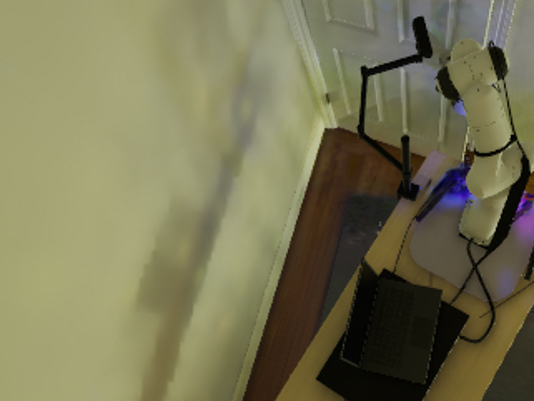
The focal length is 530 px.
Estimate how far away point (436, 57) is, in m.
2.24
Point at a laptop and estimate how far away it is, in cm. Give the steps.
Location: (413, 310)
Edges: (381, 374), (402, 283)
Size in the image = sqrt((402 - 381)^2 + (374 - 283)^2) = 93 px
Actual size: about 33.5 cm
Depth = focal length * actual size / size in the image = 530 * 33.5 / 93 = 190.9 cm
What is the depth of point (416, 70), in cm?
239.2
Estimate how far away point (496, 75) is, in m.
1.60
